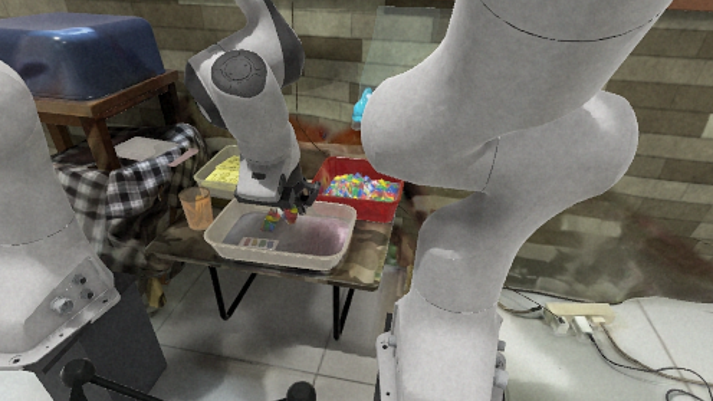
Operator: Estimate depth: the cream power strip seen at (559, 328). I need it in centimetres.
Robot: It's 93.0 cm away.
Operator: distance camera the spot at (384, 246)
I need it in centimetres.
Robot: I'd say 79.8 cm.
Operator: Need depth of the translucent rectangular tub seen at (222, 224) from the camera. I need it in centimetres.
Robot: It's roughly 79.5 cm from the lens.
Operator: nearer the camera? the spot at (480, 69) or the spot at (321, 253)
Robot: I'd say the spot at (480, 69).
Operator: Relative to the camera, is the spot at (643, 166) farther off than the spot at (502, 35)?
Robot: yes
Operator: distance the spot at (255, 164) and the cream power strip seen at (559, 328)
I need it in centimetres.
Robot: roughly 80.8 cm
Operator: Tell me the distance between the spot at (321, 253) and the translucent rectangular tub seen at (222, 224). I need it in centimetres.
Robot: roughly 21.4 cm
